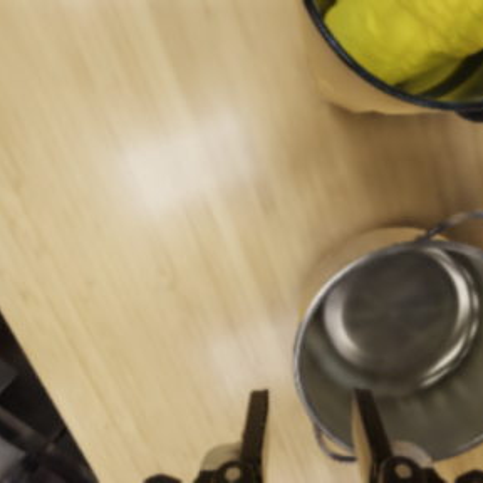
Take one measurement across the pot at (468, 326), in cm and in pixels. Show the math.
Real span: about 12.4 cm
Edge pixels: (393, 228), (440, 461)
Span in the image = sqrt((440 - 393)^2 + (461 - 228)^2) = 238 px
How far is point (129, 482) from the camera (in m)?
0.264
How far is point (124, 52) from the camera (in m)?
0.198
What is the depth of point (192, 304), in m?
0.233
